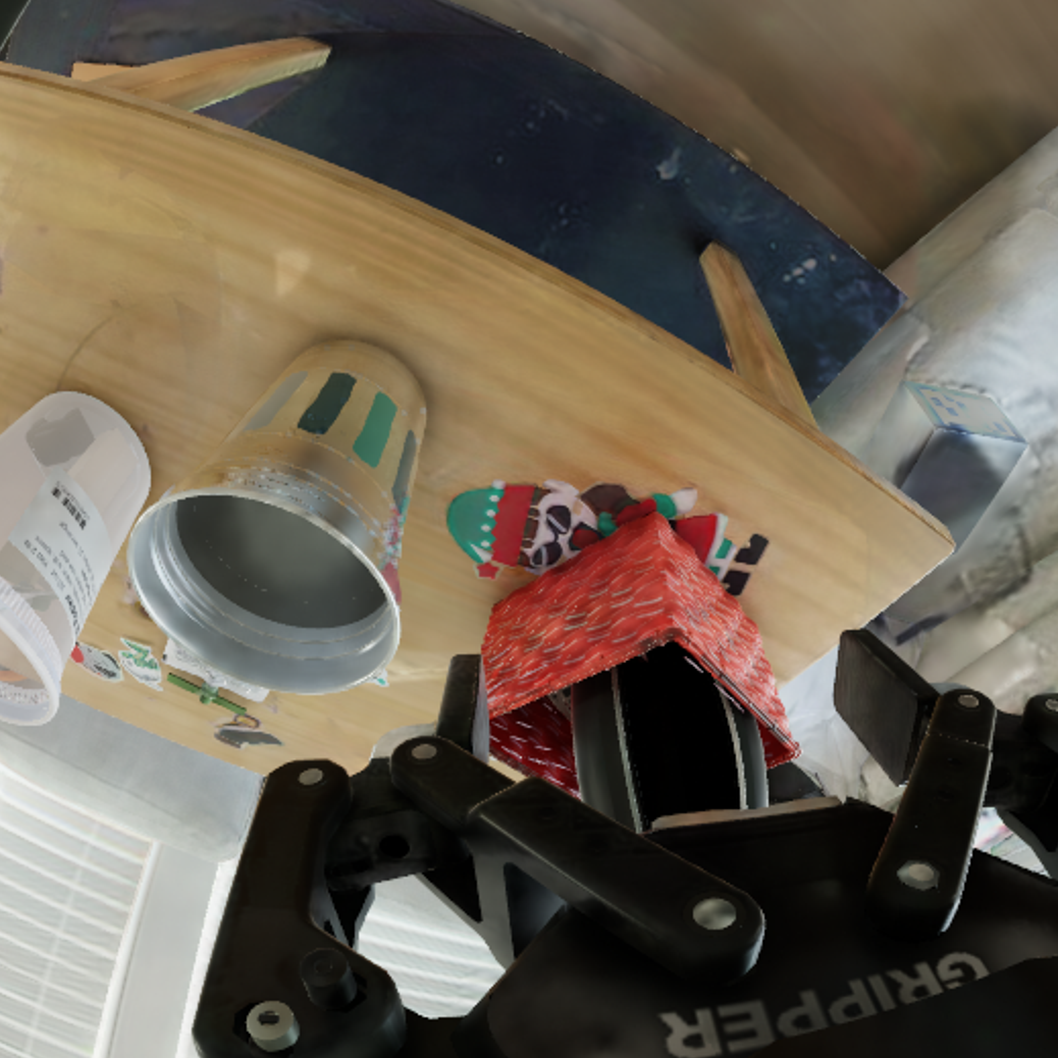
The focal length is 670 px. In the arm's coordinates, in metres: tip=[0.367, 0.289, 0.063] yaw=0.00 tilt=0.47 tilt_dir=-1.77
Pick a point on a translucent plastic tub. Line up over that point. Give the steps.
Translucent plastic tub: pixel (41, 567)
Spot straight below the gripper: (630, 368)
Error right in the image ≈ -0.241 m
Error up in the image ≈ -0.019 m
Image right, in the arm's axes = (cos(yaw), sin(yaw)) = (cos(0.00), sin(0.00)) = (1.000, 0.000)
Image up, in the arm's axes = (-sin(yaw), cos(yaw)) = (0.000, 1.000)
Move = error right · image right + error up · image up = -0.241 · (1.000, 0.000) + (-0.019) · (0.000, 1.000) = (-0.241, -0.019) m
New position = tip + move = (0.367, 0.289) + (-0.241, -0.019) = (0.126, 0.270) m
Length of the move = √((-0.241)² + (-0.019)²) = 0.242 m
Lined up already (within 0.02 m)? 0.242 ≥ 0.02, so no
